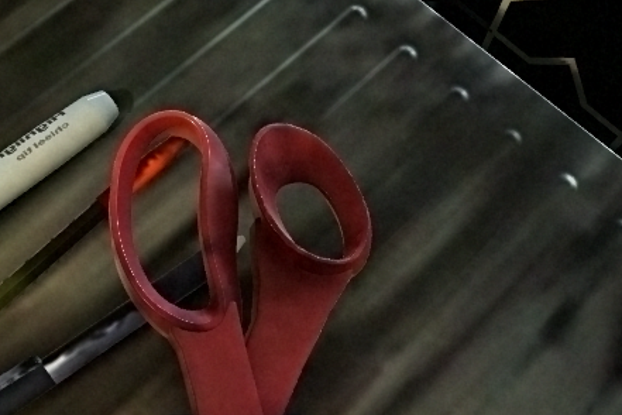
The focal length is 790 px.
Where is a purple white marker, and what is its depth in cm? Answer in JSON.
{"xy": [10, 167], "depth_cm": 29.1}
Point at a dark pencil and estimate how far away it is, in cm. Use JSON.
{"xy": [78, 230], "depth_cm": 29.3}
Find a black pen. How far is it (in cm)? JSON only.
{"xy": [113, 328], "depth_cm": 27.7}
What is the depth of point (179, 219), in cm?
30.5
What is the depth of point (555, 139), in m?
0.328
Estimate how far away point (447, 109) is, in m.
0.328
